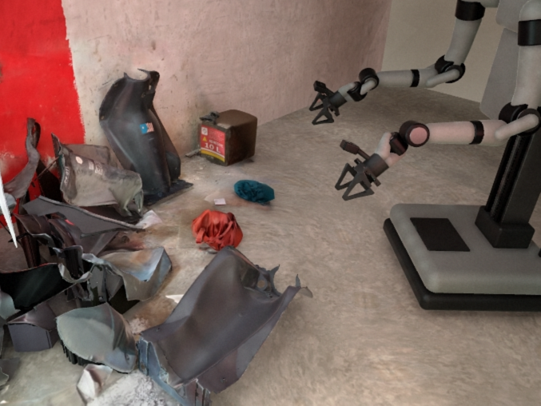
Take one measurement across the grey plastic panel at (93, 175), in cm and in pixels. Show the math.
Actual span ≈ 35.9 cm
Endpoints: (56, 167), (142, 187)
Apparent span = √((142 - 56)² + (187 - 167)²) = 88 px
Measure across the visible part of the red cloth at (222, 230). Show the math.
Actual span ≈ 22.4 cm
Endpoints: (191, 227), (242, 233)
Apparent span = √((242 - 191)² + (233 - 227)²) = 51 px
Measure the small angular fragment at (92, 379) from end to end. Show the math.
Actual span ≈ 8.9 cm
Endpoints: (84, 393), (101, 365)
Apparent span = √((101 - 84)² + (393 - 365)²) = 33 px
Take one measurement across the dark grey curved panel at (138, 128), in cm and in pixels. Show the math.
Actual span ≈ 58.5 cm
Endpoints: (123, 77), (160, 199)
Apparent span = √((160 - 123)² + (199 - 77)²) = 127 px
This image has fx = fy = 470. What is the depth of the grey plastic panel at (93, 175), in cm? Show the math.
Distance = focal length × actual span / apparent span = 470 × 35.9 / 88 = 191.7 cm
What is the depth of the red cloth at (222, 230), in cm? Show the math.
Distance = focal length × actual span / apparent span = 470 × 22.4 / 51 = 206.4 cm
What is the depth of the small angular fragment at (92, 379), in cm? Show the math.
Distance = focal length × actual span / apparent span = 470 × 8.9 / 33 = 126.8 cm
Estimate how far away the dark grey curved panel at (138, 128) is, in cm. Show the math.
Distance = focal length × actual span / apparent span = 470 × 58.5 / 127 = 216.5 cm
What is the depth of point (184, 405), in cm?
130.6
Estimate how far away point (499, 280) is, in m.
1.55
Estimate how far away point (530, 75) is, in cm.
119.7
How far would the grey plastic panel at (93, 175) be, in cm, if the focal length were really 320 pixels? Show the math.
Distance = focal length × actual span / apparent span = 320 × 35.9 / 88 = 130.5 cm
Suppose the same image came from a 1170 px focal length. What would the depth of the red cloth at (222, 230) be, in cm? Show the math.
Distance = focal length × actual span / apparent span = 1170 × 22.4 / 51 = 513.9 cm
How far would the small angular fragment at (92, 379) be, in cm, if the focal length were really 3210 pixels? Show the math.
Distance = focal length × actual span / apparent span = 3210 × 8.9 / 33 = 865.7 cm
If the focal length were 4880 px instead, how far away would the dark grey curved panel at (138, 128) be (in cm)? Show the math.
Distance = focal length × actual span / apparent span = 4880 × 58.5 / 127 = 2247.9 cm
